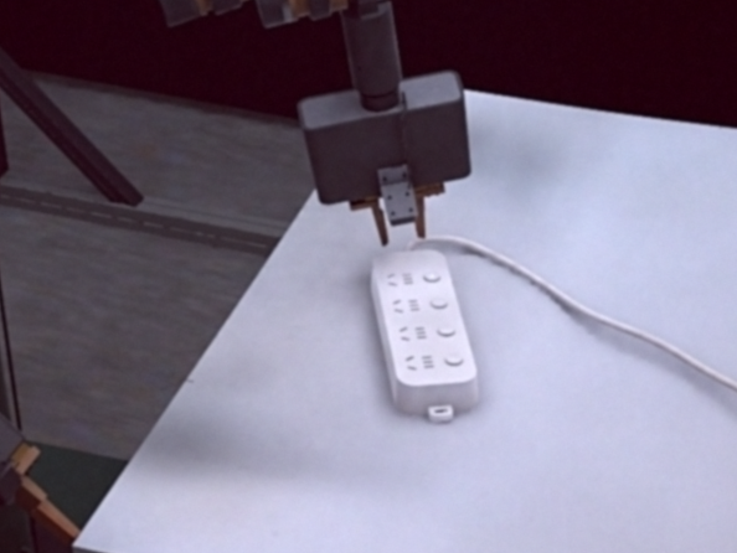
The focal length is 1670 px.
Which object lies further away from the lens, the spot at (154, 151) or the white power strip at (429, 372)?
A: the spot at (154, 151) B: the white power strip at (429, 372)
A
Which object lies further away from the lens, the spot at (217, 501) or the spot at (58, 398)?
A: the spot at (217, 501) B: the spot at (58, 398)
B
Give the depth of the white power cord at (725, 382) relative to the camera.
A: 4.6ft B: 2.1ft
A
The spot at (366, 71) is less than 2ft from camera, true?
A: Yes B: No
B
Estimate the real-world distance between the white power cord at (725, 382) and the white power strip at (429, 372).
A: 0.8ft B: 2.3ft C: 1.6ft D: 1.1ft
A
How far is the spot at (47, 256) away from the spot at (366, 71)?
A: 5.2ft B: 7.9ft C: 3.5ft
A
